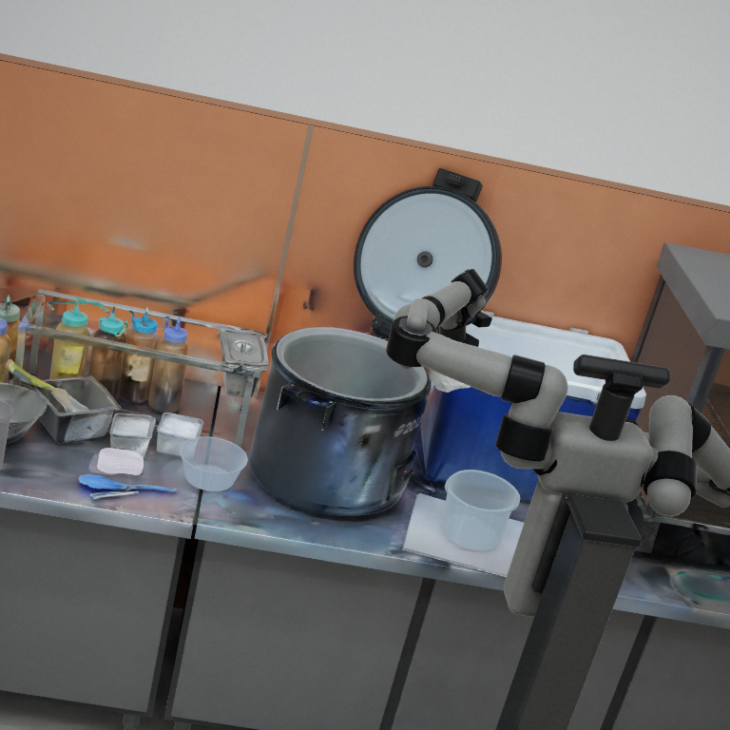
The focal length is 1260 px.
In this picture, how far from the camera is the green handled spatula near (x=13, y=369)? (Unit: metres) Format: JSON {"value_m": 2.97}
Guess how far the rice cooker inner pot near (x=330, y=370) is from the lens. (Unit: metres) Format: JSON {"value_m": 3.13}
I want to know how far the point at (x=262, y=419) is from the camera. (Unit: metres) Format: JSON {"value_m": 2.95}
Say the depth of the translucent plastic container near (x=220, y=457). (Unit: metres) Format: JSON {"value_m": 3.02}
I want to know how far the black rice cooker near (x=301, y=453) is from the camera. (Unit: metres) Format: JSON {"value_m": 2.86}
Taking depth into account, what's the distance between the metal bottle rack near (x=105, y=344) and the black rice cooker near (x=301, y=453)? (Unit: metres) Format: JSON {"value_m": 0.55}
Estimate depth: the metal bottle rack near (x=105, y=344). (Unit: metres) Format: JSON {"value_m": 2.99}
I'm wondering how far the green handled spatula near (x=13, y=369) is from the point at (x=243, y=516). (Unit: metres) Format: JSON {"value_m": 0.65}
